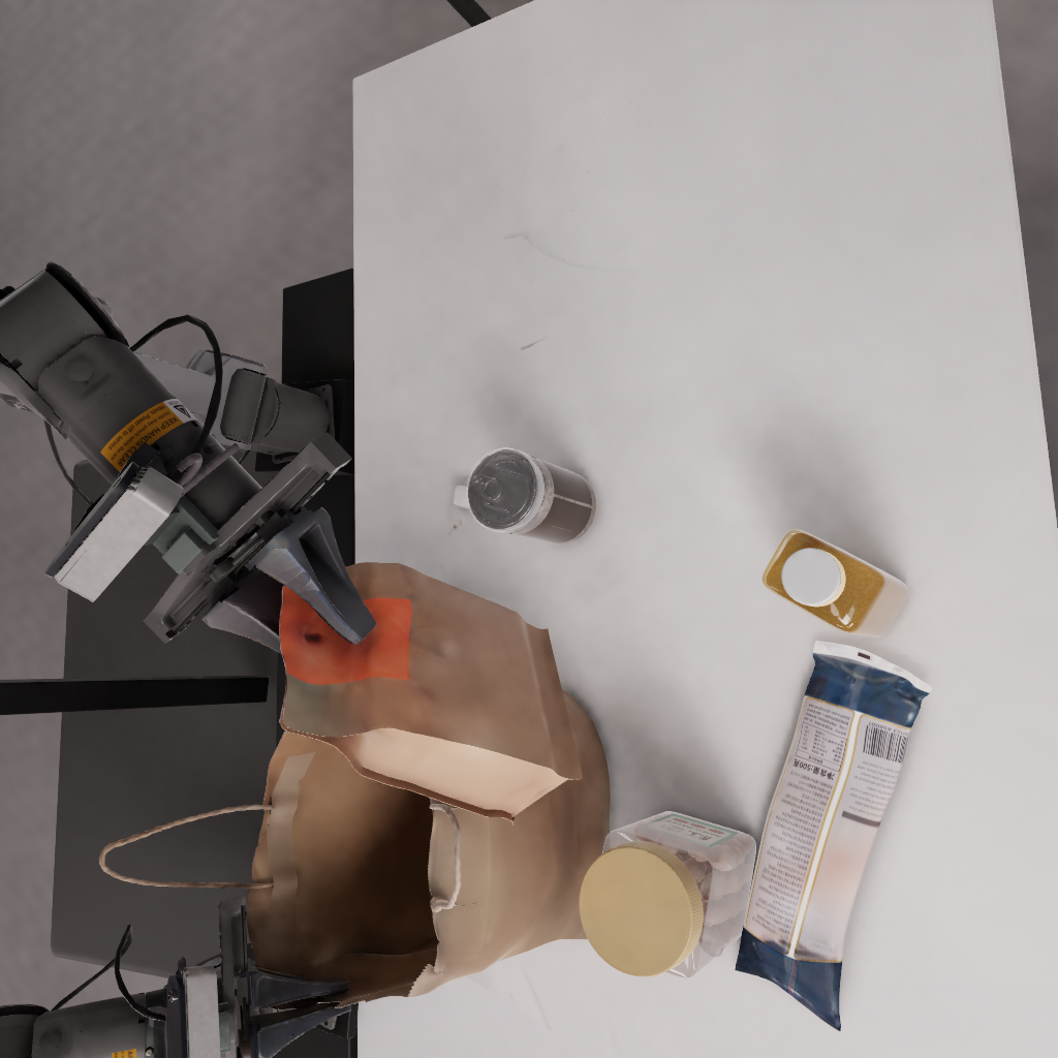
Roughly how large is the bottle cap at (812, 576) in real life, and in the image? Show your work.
Actual span ≈ 4.5 cm
Opposite edges: (782, 569), (845, 585)
Apparent span = sqrt((845 - 782)^2 + (585 - 569)^2) = 65 px
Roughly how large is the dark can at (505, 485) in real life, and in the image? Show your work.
Actual span ≈ 7.6 cm
Opposite edges: (491, 529), (518, 449)
Apparent span = sqrt((518 - 491)^2 + (529 - 449)^2) = 84 px
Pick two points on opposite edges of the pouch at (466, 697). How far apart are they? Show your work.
Actual span ≈ 18.2 cm
Opposite edges: (280, 637), (572, 732)
Apparent span = sqrt((572 - 280)^2 + (732 - 637)^2) = 307 px
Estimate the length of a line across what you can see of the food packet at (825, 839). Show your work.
Actual span ≈ 28.7 cm
Opposite edges: (785, 992), (875, 655)
Apparent span = sqrt((875 - 785)^2 + (992 - 655)^2) = 349 px
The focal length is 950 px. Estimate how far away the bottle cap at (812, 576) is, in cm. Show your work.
Depth = focal length * actual span / apparent span = 950 * 4.5 / 65 = 65.8 cm
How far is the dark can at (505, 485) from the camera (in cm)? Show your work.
Depth = focal length * actual span / apparent span = 950 * 7.6 / 84 = 86.0 cm
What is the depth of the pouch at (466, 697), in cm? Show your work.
Depth = focal length * actual span / apparent span = 950 * 18.2 / 307 = 56.3 cm
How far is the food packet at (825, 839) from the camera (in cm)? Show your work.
Depth = focal length * actual span / apparent span = 950 * 28.7 / 349 = 78.1 cm
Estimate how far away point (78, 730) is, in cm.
137.9
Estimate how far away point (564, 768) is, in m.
0.547
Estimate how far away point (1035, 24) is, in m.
1.497
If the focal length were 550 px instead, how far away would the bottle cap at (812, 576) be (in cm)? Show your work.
Depth = focal length * actual span / apparent span = 550 * 4.5 / 65 = 38.1 cm
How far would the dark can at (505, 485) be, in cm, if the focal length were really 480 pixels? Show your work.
Depth = focal length * actual span / apparent span = 480 * 7.6 / 84 = 43.4 cm
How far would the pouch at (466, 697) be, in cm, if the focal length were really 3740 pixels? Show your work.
Depth = focal length * actual span / apparent span = 3740 * 18.2 / 307 = 221.7 cm
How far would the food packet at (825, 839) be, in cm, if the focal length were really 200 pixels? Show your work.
Depth = focal length * actual span / apparent span = 200 * 28.7 / 349 = 16.4 cm
